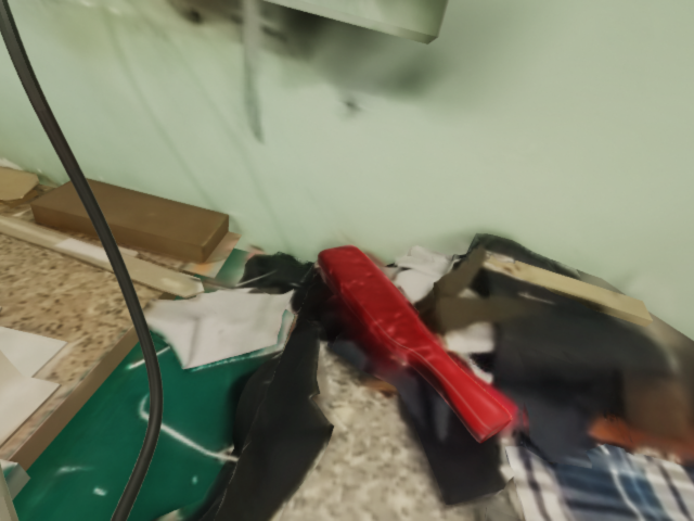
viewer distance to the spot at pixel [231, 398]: 329 millimetres
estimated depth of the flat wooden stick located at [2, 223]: 423 millimetres
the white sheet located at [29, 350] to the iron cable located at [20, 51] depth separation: 90 millimetres
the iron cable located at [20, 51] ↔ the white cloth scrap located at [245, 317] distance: 268 millimetres
